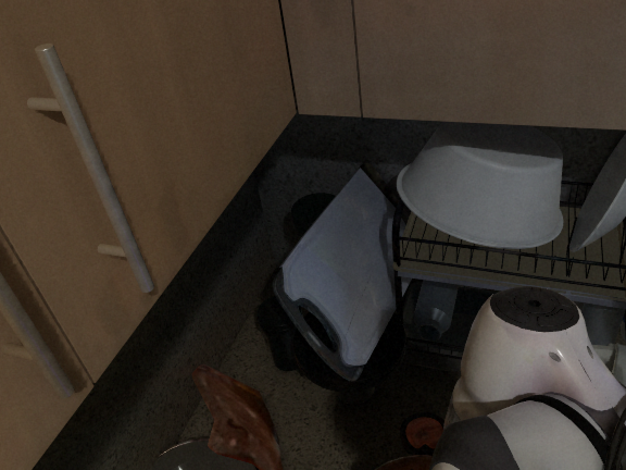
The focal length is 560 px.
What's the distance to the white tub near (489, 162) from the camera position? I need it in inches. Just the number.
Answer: 33.4
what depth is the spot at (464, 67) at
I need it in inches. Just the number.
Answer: 26.6
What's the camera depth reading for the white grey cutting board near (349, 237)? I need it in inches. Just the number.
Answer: 40.5
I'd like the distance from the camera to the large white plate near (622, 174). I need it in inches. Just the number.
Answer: 36.7
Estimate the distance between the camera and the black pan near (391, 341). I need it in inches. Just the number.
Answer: 39.7
